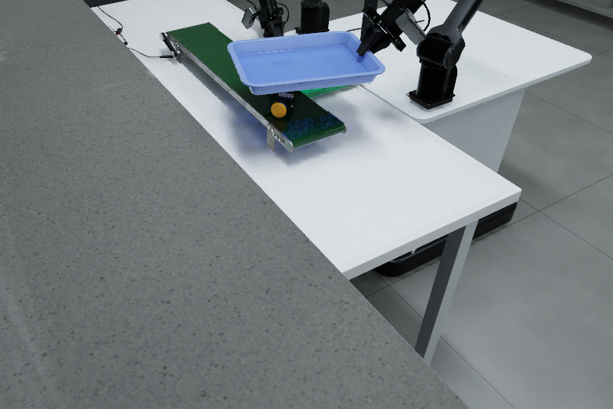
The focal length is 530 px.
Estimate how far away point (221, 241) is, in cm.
90.7
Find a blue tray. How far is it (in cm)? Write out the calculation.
Position in the image: (331, 54)
Edge pixels: (236, 68), (374, 55)
Size in the image = sqrt((374 - 236)^2 + (68 - 55)^2) = 139 px
Physical size: about 32.0 cm
Distance from the camera = focal length * physical size / size in the image = 530 * 32.0 / 139 = 122.0 cm
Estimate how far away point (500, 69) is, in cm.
158.1
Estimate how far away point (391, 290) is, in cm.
189.7
